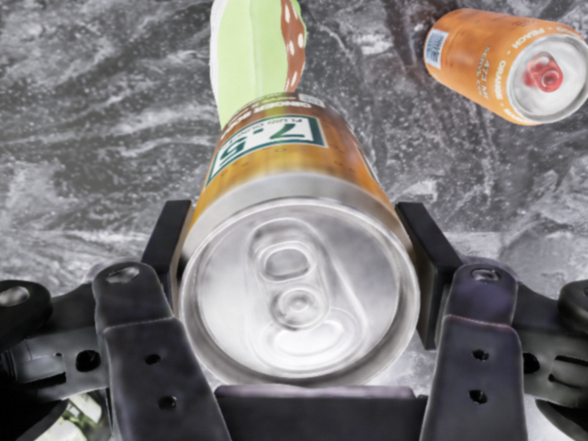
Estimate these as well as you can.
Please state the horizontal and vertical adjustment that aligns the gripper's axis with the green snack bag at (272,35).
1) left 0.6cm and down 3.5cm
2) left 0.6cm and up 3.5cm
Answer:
2) left 0.6cm and up 3.5cm
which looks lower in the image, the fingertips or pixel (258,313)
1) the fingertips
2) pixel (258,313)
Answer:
2) pixel (258,313)
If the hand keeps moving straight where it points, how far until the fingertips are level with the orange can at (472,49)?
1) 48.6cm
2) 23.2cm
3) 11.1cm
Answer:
2) 23.2cm
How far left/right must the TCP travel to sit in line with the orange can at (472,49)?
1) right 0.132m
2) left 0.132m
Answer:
1) right 0.132m
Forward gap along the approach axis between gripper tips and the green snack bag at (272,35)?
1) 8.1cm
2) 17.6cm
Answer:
2) 17.6cm
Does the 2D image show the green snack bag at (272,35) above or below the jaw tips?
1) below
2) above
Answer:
2) above
